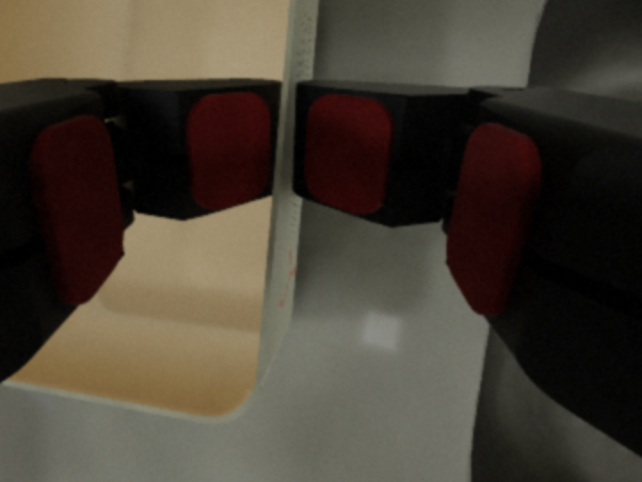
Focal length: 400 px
the spot at (20, 75) depth value	14.6 cm
true distance the spot at (561, 434) to the spot at (20, 75)	41.8 cm
greater camera distance (the spot at (56, 66), the spot at (128, 232))	the spot at (128, 232)
depth reading for the spot at (498, 143)	7.4 cm
the spot at (128, 232)–the spot at (498, 143) distance	20.5 cm
distance the spot at (54, 226) to the spot at (489, 479)	34.4 cm
